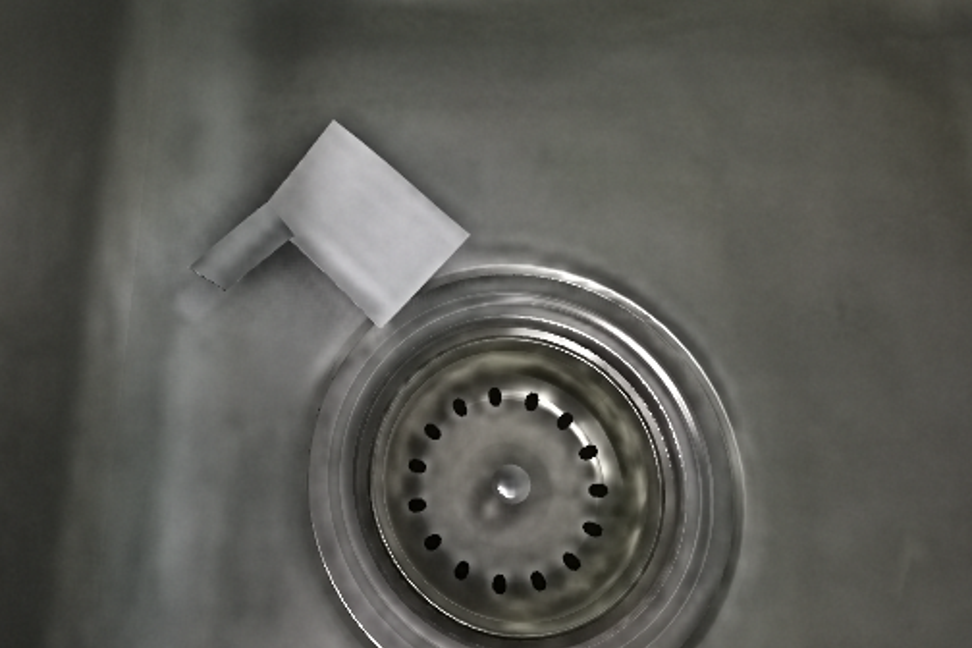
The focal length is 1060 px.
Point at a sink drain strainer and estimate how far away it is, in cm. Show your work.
Position in the image: (471, 475)
Opposite edges: (516, 336), (516, 640)
Size in pixels = 640 − 336 = 304 px
Actual size ≈ 8.0 cm
Distance from the camera = focal length × actual size ÷ size in pixels = 1060 × 8.0 ÷ 304 = 27.9 cm
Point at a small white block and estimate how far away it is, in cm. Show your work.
Position in the image: (409, 245)
Opposite edges: (272, 196), (396, 314)
Size in pixels = √((396 − 272)² + (314 − 196)²) = 171 px
Actual size ≈ 4.6 cm
Distance from the camera = focal length × actual size ÷ size in pixels = 1060 × 4.6 ÷ 171 = 28.5 cm
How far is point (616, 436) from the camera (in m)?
0.303
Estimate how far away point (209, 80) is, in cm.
31.3
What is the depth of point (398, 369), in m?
0.291
